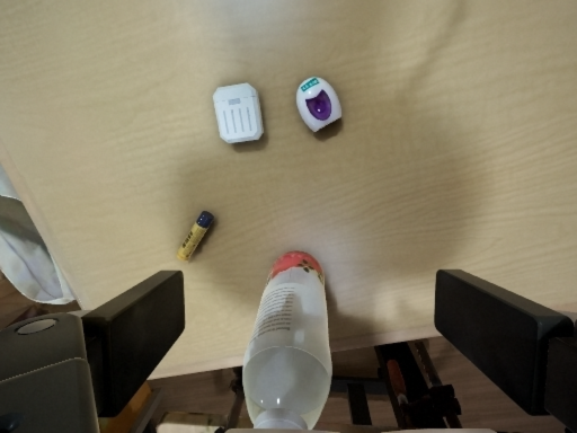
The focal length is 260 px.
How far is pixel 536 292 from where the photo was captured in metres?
0.311

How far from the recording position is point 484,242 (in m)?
0.299

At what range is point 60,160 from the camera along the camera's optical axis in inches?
12.28

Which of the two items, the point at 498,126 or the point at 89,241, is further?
the point at 89,241

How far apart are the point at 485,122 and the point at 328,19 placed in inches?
7.33

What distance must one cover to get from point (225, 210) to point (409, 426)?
18.86 inches

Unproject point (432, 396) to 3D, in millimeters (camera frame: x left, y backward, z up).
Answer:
(-263, -477, -329)

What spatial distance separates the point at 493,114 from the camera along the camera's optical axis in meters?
0.261

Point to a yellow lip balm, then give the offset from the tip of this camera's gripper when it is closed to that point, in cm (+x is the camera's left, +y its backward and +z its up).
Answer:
[187,249], offset (12.9, -21.2, -1.3)

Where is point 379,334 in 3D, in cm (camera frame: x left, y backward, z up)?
(-12.0, -34.5, -15.6)

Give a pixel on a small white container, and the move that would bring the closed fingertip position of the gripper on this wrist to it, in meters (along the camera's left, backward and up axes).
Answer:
(326,106), offset (-0.029, -0.149, 0.133)

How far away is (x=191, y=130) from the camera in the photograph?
289mm

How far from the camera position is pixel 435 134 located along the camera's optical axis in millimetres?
270

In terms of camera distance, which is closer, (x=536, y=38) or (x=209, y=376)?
(x=536, y=38)

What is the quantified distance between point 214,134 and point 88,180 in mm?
170

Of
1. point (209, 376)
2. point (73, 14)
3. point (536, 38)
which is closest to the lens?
point (536, 38)

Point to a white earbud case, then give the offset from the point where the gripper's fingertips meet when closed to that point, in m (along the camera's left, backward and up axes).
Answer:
[245,109], offset (0.051, -0.156, 0.133)

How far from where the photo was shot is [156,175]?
0.307 metres

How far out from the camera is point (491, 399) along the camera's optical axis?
1.297 m

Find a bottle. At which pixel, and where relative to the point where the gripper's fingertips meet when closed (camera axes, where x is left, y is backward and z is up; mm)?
[294,369], offset (4, -59, -67)

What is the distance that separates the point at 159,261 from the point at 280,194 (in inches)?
7.23
